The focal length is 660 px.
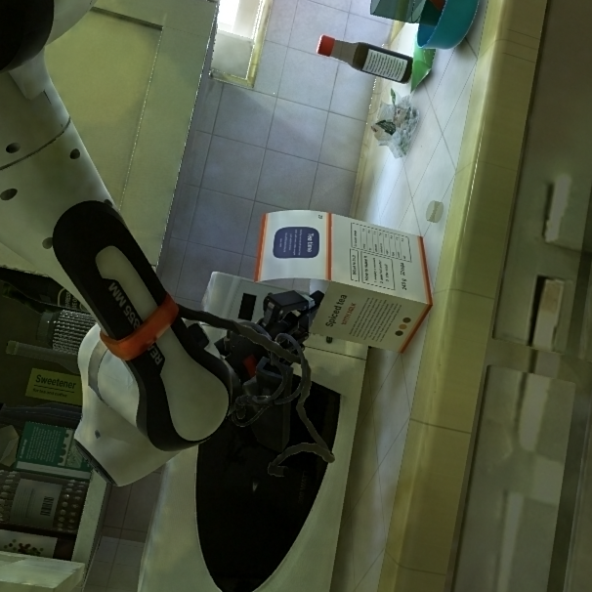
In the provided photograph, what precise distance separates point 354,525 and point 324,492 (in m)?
0.060

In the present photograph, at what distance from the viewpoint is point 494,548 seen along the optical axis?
75.8cm

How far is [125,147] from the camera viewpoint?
0.941m

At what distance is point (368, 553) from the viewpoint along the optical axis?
81.3 cm

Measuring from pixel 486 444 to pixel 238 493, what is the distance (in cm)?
32.3

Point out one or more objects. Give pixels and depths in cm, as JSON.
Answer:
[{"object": "green tea box", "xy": [44, 458], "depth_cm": 94.2}, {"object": "small yellow box", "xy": [51, 381], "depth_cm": 111.1}, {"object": "blue bowl", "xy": [465, 10], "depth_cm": 86.8}, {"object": "green snack packet", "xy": [423, 67], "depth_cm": 102.9}, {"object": "soy sauce bottle", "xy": [401, 71], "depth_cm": 112.5}]

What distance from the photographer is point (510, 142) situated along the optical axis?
77.1cm

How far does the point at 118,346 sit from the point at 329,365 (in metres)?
0.434

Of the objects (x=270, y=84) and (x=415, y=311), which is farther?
(x=270, y=84)

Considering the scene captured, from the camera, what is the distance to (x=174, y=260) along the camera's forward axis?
4.098 feet

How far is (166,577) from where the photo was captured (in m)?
0.824

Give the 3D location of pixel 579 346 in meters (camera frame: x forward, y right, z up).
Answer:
(0.807, 0.348, -0.062)

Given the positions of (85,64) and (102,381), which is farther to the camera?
(85,64)

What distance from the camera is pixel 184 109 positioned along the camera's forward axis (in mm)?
952

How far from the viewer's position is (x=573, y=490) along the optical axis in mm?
792

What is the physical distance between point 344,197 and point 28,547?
82.7cm

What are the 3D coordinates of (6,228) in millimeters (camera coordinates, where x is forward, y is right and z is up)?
(509, -225, 53)

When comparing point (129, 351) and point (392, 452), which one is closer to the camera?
point (129, 351)
